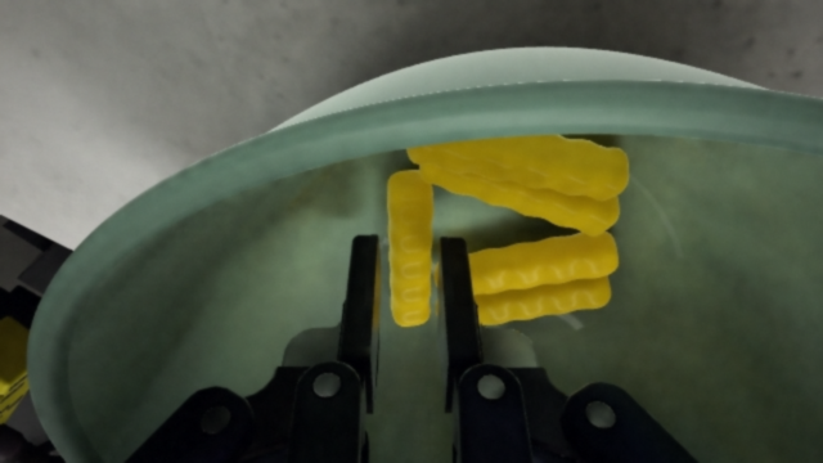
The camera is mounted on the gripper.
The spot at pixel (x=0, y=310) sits 293 millimeters from the gripper's fingertips.
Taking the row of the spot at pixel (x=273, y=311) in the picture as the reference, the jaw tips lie above it.
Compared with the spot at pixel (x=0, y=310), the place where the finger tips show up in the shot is higher.
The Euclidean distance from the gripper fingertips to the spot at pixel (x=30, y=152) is 127 millimeters.
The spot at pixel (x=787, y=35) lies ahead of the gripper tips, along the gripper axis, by 23 millimeters.
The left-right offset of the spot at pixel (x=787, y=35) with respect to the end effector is 85 millimeters to the right.
